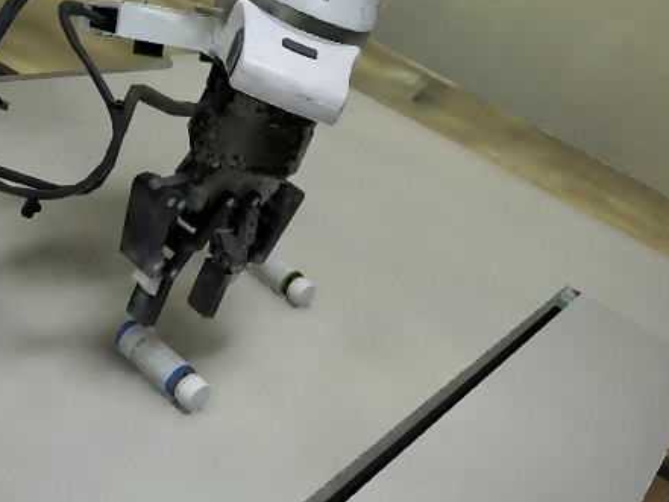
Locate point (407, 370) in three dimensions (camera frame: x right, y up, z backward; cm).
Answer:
(5.9, -9.8, -94.2)

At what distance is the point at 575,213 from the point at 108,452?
1.040 meters

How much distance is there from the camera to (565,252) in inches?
55.45

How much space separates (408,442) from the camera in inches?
41.95

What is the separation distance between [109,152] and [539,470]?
43.7 centimetres

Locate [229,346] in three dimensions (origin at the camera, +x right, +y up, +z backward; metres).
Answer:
(-0.079, -0.072, -0.857)

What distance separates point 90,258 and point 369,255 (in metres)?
0.335

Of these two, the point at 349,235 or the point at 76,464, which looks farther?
the point at 349,235

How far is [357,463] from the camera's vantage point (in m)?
0.798

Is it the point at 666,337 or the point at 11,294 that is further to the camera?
the point at 666,337

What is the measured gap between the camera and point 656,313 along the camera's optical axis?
1.337 meters

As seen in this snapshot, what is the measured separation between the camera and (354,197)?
1278 millimetres

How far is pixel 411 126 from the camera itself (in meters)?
1.664

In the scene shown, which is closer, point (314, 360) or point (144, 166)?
point (314, 360)

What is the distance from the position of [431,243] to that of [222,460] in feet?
1.874

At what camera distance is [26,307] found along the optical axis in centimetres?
78.9

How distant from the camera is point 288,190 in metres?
0.763
